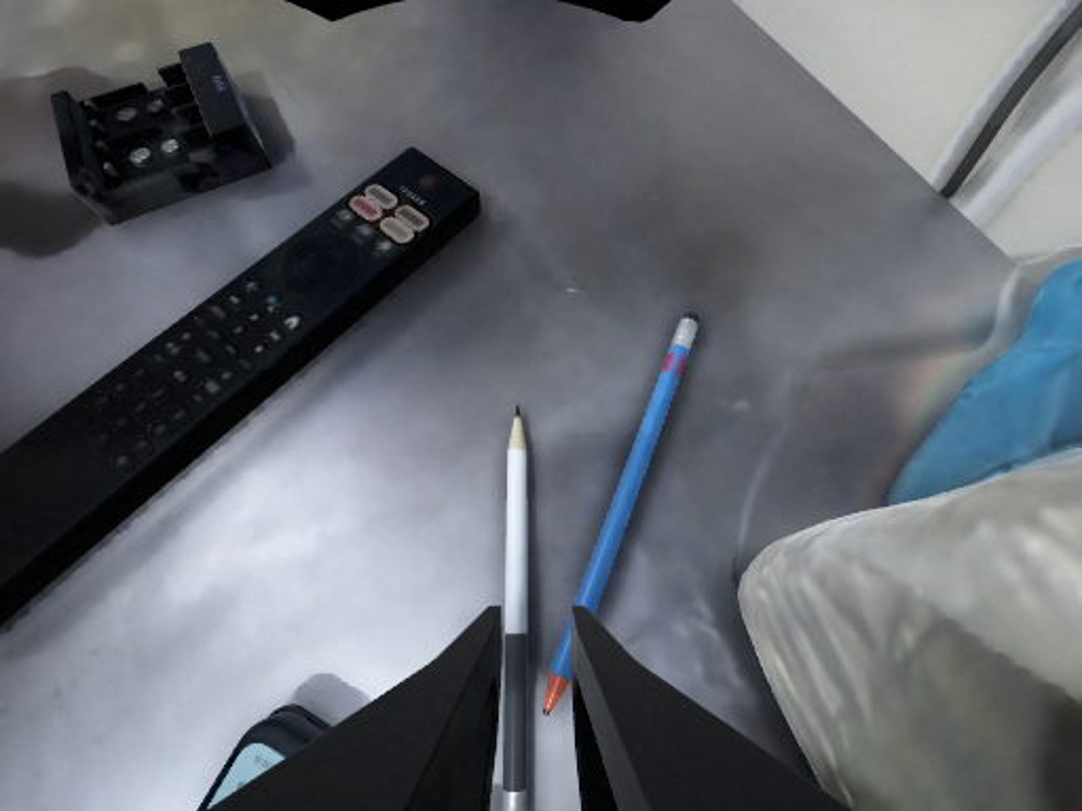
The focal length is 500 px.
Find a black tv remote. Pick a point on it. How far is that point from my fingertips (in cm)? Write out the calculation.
Where the fingertips would meet: pixel (536, 630), depth ≈ 11.2 cm
Black tv remote: pixel (94, 450), depth ≈ 17.0 cm
Ahead = object depth − fingertip depth = 17.0 − 11.2 = 5.8 cm
Right of the fingertips ≈ -15.2 cm
Down from the fingertips ≈ -3.5 cm
Distance = √(ahead² + right² + down²) = √(5.8² + (-15.2)² + (-3.5)²) = 16.6 cm
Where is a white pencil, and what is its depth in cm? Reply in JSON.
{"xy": [514, 491], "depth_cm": 17.6}
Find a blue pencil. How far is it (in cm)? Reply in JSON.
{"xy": [590, 594], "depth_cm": 16.2}
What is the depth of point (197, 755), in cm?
15.1
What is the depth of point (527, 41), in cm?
28.3
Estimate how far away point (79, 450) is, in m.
0.170
